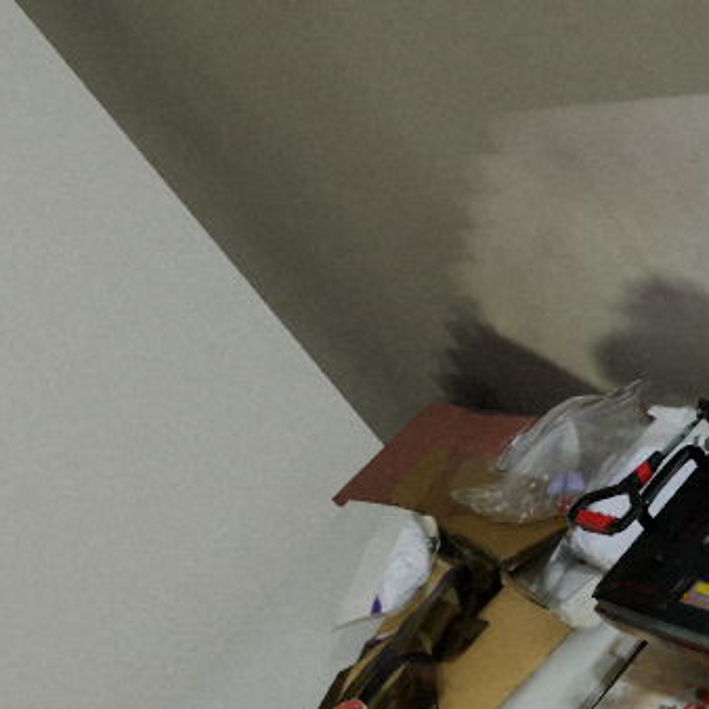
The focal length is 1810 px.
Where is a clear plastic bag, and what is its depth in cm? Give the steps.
Pixel: (542, 479)
Endpoints: (491, 522), (641, 382)
Apparent size = √((641 - 491)² + (522 - 382)²) = 205 px
True size ≈ 35.6 cm
Depth = focal length × true size / apparent size = 1810 × 35.6 / 205 = 314.3 cm
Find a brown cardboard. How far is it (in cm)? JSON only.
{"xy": [508, 630], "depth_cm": 292.9}
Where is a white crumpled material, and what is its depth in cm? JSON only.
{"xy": [395, 563], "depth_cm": 299.0}
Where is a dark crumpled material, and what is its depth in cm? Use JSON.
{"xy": [462, 592], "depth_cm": 300.0}
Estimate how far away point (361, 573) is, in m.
3.066
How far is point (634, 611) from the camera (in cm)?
246.1
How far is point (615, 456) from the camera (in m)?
3.071
